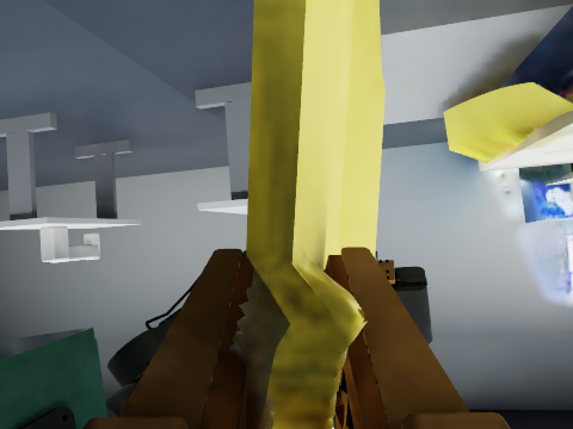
In terms of distance to the camera, between pixel (299, 237) and the yellow sheet @ (492, 134) the larger belongs to the yellow sheet @ (492, 134).
Between pixel (59, 404) and the yellow sheet @ (492, 134), the distance is 843 millimeters.
Measured in 3D, the distance from pixel (356, 140) to pixel (538, 23) is 571 millimeters.
Checking pixel (356, 140) against pixel (416, 417), the one with less depth is pixel (416, 417).
The range from the camera to pixel (393, 278) is 473 millimeters.
From the look of it, pixel (538, 23) is 564 millimeters from the camera.
Of pixel (352, 344) and pixel (59, 404), the more distant from the viewpoint is pixel (59, 404).
